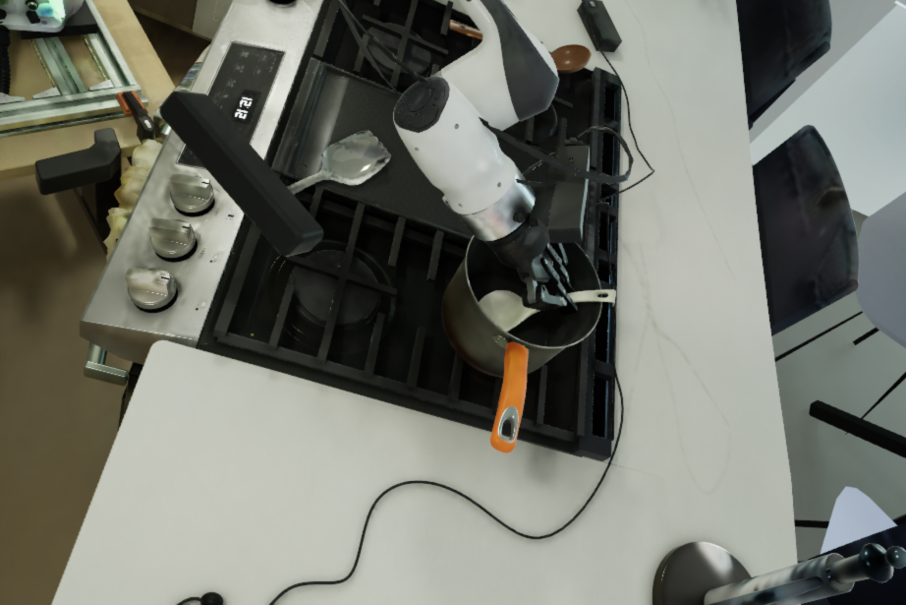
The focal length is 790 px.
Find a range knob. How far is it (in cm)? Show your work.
Pixel: (168, 236)
Edge pixels: (170, 257), (172, 219)
Apparent size = √((172 − 170)² + (257 − 219)²) = 38 px
True size ≈ 4.6 cm
Depth = focal length × true size ÷ apparent size = 790 × 4.6 ÷ 38 = 95.6 cm
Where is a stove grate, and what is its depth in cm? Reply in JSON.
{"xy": [229, 339], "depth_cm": 93.7}
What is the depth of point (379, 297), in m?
1.081
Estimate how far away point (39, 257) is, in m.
1.824
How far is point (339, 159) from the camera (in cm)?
112.4
